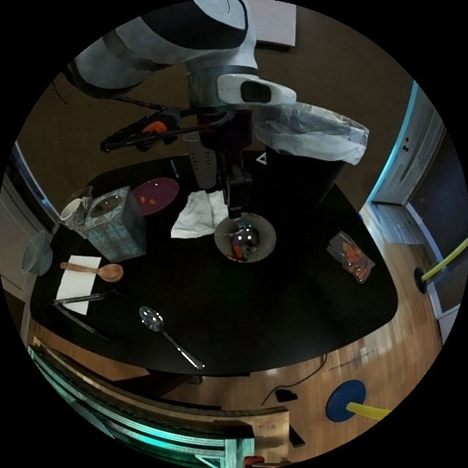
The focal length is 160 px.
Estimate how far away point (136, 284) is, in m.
0.31
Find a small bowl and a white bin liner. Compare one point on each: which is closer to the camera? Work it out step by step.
Small bowl: pixel (263, 244), depth ~ 35.5 cm
White bin liner: pixel (318, 135), depth ~ 21.9 cm
Comparison: 21.9 < 35.5
Answer: white bin liner
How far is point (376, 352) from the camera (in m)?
0.64
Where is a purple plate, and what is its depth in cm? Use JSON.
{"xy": [154, 189], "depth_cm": 51.4}
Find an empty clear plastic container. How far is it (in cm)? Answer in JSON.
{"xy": [50, 254], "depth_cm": 31.3}
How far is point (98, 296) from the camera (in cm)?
25.9
